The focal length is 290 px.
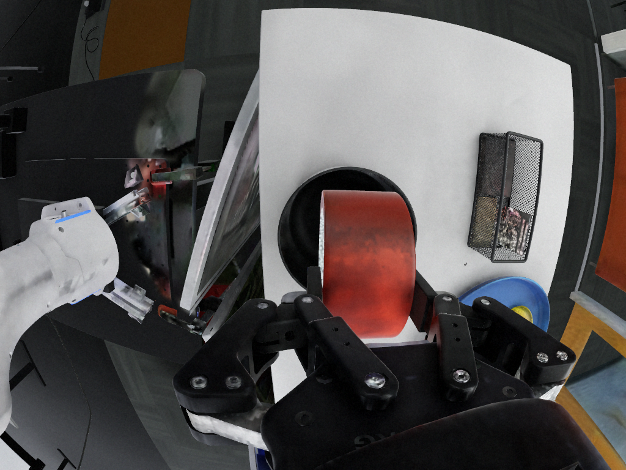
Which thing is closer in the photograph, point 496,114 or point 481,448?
point 481,448

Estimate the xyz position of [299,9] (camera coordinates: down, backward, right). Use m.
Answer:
(-0.265, -0.264, -0.016)

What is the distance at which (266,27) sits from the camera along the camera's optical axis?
271 mm

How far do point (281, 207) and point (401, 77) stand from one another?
209mm

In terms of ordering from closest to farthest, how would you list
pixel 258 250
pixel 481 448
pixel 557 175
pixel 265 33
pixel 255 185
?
pixel 481 448
pixel 265 33
pixel 557 175
pixel 255 185
pixel 258 250

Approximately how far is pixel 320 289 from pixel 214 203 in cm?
30.7

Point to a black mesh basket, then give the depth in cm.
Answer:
[507,146], 24.7 cm

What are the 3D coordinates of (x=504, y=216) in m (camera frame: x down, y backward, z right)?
(-0.024, -0.317, 0.249)

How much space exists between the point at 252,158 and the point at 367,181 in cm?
24.7

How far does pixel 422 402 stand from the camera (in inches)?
2.57

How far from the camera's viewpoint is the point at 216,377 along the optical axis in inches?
2.80

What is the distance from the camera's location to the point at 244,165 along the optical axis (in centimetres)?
43.8

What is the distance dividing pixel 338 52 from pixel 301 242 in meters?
0.226

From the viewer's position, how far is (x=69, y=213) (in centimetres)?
38.3

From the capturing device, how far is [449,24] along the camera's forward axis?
262mm

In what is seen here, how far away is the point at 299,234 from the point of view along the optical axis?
0.329m

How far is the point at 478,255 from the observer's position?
345 millimetres

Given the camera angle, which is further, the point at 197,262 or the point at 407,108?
the point at 197,262
